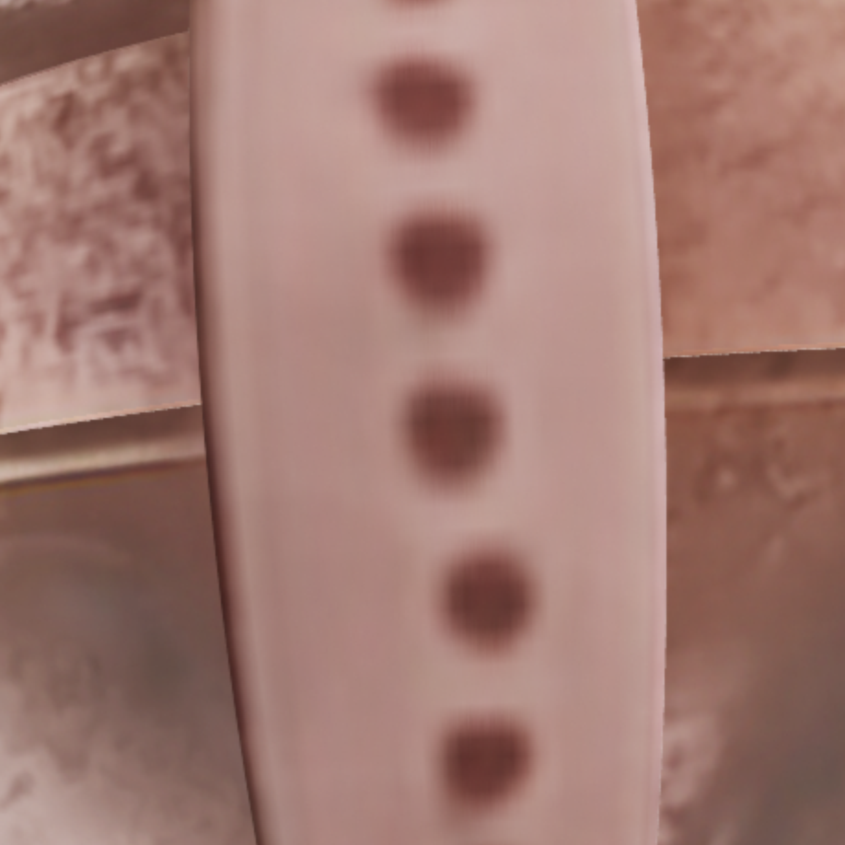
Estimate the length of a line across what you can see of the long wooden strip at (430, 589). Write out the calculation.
Real span ≈ 3.0 cm
Opposite edges: (221, 600), (666, 577)
Span in the image = sqrt((666 - 221)^2 + (600 - 577)^2) = 446 px
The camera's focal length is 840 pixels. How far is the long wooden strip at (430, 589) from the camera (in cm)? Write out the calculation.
Depth = focal length * real span / span in the image = 840 * 3.0 / 446 = 5.7 cm
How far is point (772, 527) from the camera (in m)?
0.197
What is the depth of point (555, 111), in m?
0.049
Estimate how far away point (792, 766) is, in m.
0.209
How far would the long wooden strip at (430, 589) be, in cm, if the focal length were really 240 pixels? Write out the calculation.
Depth = focal length * real span / span in the image = 240 * 3.0 / 446 = 1.6 cm
